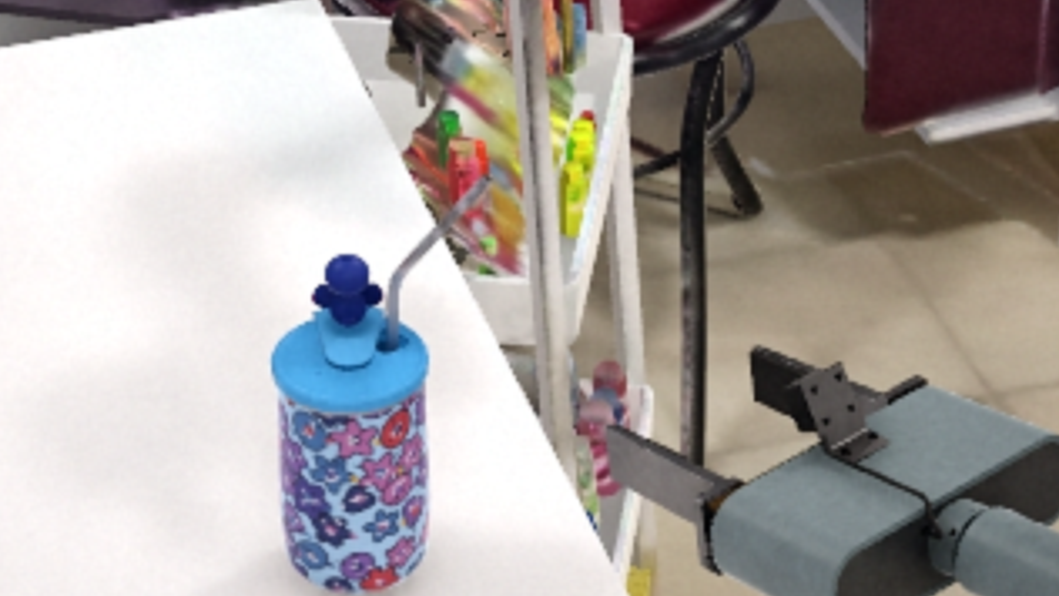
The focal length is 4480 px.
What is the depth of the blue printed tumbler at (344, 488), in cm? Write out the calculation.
Real span ≈ 7.6 cm
Edge pixels: (278, 488), (428, 488)
Span in the image = 428 − 278 = 150 px
Depth = focal length × real span / span in the image = 4480 × 7.6 / 150 = 227.0 cm
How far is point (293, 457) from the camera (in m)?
2.246
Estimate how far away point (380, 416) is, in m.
2.222
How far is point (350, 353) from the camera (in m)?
2.240
